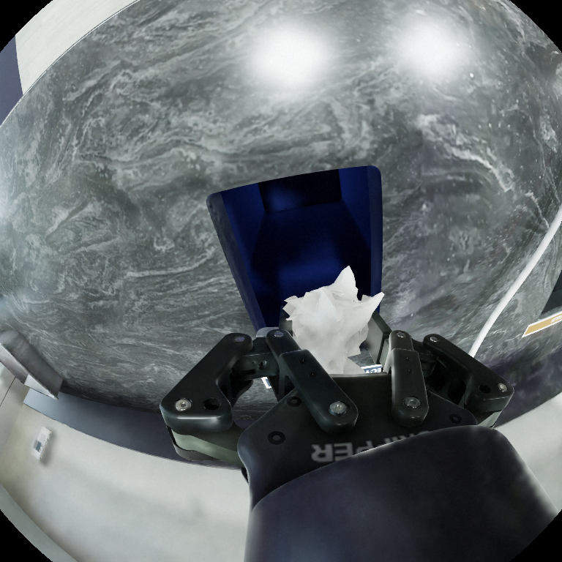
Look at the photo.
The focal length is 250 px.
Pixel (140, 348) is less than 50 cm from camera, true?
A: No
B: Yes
B: Yes
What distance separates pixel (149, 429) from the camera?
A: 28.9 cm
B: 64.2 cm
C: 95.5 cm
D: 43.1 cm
D: 43.1 cm
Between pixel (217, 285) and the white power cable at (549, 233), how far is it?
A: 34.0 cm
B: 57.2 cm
A: 34.0 cm
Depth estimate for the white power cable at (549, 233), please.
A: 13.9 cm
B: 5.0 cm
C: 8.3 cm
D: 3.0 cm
A: 13.9 cm
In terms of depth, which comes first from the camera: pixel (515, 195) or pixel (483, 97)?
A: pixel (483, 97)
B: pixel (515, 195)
A: pixel (483, 97)
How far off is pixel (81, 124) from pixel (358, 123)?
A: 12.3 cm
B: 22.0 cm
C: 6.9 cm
B: 22.0 cm
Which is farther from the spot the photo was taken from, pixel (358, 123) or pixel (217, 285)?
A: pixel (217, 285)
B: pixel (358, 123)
A: pixel (217, 285)
